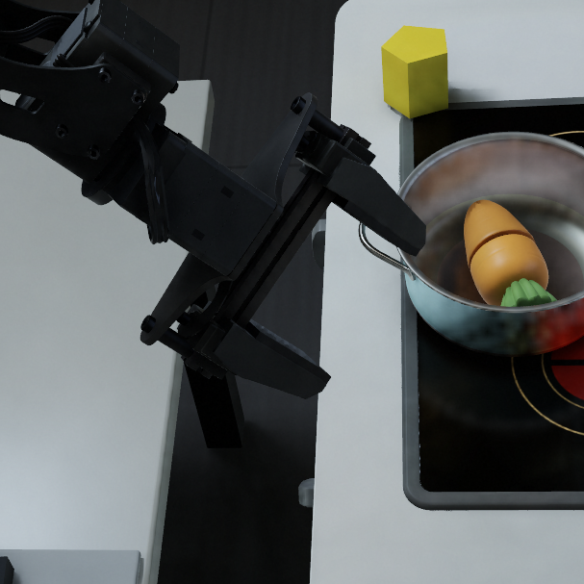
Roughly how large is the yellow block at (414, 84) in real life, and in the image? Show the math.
True size ≈ 5.4 cm
Edge pixels: (413, 26), (416, 116)
Size in pixels = √((416 − 413)² + (116 − 26)²) = 90 px
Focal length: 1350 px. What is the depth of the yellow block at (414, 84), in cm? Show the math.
Distance = focal length × true size / size in pixels = 1350 × 5.4 / 90 = 81.0 cm
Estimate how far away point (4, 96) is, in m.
1.06
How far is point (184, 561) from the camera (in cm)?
127.7
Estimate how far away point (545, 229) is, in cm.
74.4
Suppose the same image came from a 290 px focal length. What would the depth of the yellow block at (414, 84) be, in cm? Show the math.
Distance = focal length × true size / size in pixels = 290 × 5.4 / 90 = 17.4 cm
